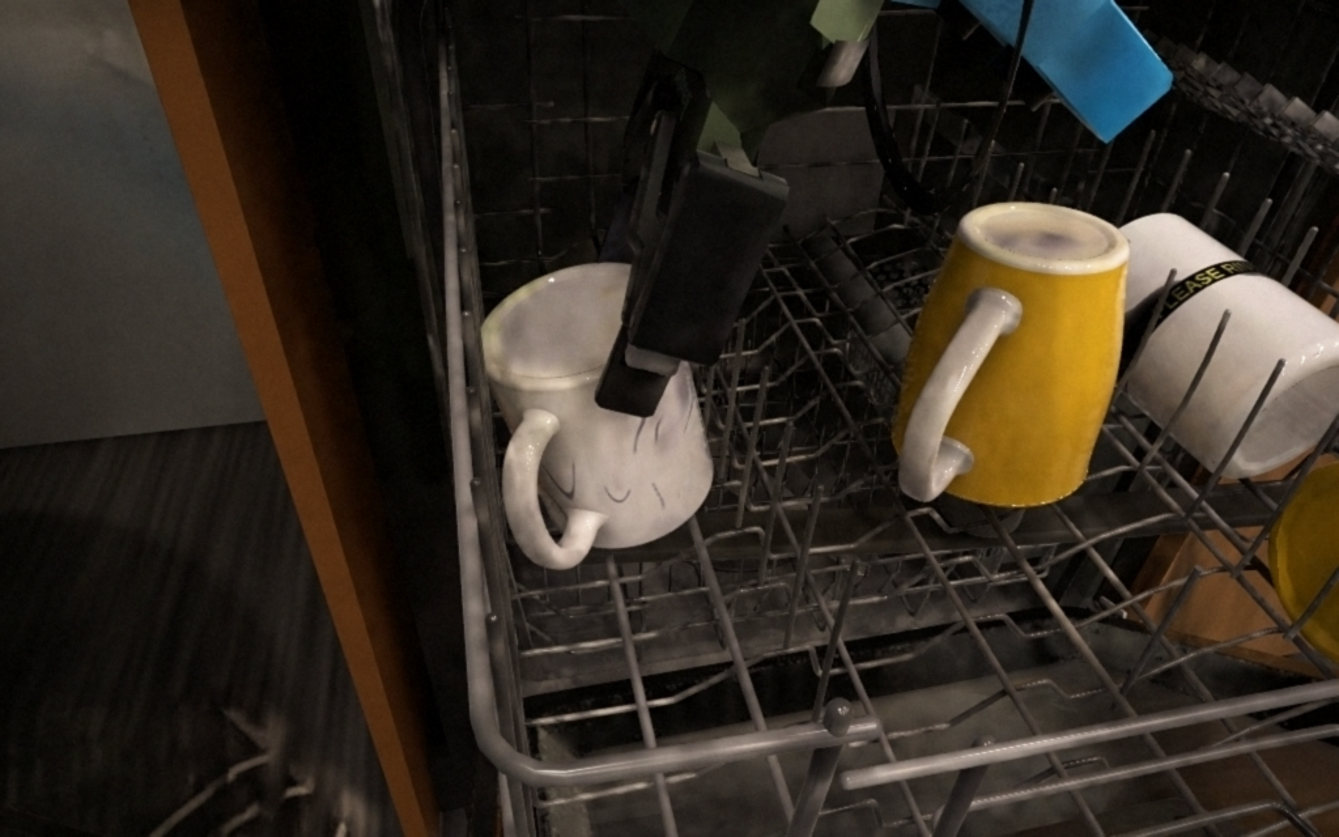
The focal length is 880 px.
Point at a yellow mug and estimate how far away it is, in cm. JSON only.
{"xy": [1042, 328], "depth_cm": 32.8}
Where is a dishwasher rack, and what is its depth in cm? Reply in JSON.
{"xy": [838, 139], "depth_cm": 59.0}
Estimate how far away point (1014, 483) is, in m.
0.362
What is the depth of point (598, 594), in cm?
90.7
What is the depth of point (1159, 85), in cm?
23.1
